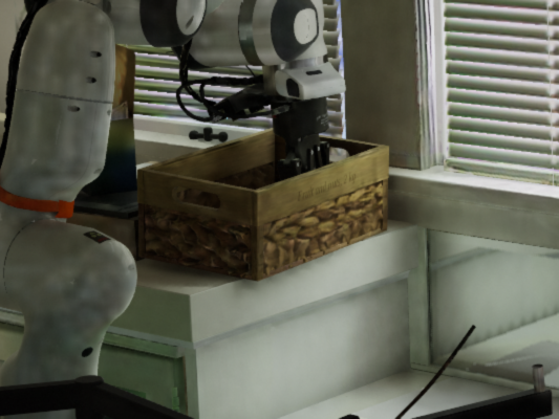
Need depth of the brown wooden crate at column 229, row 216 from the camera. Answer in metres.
The camera is 3.24 m from the brown wooden crate at column 229, row 216.

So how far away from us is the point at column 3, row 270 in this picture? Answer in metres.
Depth: 2.84 m.

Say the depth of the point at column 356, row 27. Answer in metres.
About 3.50 m from the camera.

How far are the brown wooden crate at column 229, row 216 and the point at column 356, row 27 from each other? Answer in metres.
Approximately 0.40 m.

